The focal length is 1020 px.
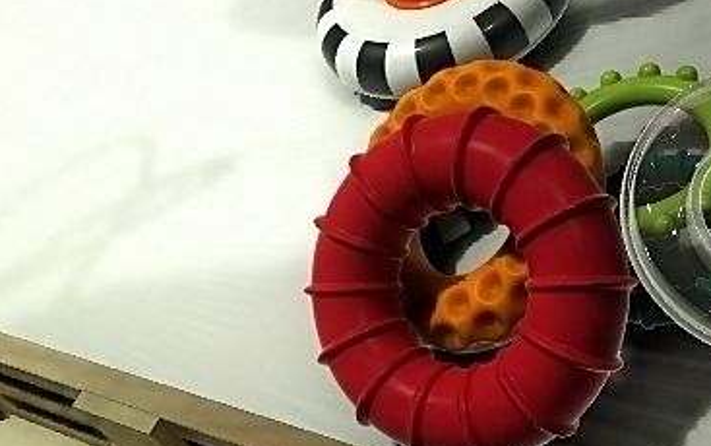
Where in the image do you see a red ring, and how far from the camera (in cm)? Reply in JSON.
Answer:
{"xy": [353, 251], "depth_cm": 27.9}

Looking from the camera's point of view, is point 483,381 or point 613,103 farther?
point 613,103

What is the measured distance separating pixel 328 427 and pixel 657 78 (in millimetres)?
146

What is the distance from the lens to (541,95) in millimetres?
283

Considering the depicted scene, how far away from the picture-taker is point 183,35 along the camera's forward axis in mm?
498

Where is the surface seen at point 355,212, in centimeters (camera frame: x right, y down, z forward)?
(0.0, -0.3, 27.8)

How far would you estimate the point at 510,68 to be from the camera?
29.4 centimetres

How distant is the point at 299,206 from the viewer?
1.244 ft

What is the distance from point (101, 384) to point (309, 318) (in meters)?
0.082

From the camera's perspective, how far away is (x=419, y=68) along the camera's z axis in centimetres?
37.0

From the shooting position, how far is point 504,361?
0.832ft

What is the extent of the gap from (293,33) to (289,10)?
2.0cm

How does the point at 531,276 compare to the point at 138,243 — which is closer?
the point at 531,276

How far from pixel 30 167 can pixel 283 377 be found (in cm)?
20.5

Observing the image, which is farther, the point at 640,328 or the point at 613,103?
the point at 613,103

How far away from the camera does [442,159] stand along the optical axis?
0.262m

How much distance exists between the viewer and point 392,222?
27.6 centimetres

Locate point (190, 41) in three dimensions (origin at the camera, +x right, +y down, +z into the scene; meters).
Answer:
(-0.077, -0.085, 0.492)
